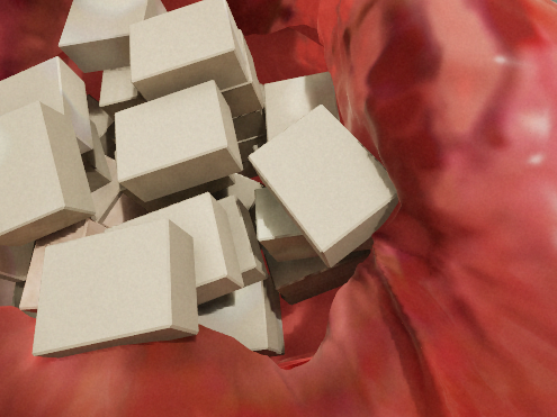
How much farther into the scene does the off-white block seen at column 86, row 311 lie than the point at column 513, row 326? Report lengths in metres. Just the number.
0.027

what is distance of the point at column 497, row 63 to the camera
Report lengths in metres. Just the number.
0.081

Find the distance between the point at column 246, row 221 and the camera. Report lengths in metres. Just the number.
0.150

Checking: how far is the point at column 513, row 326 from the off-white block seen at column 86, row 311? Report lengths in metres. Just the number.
0.092

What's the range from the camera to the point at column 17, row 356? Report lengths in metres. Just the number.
0.121

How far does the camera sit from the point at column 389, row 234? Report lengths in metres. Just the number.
0.114

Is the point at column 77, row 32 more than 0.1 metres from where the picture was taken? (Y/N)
Y

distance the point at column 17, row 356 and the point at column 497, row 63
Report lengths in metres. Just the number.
0.139

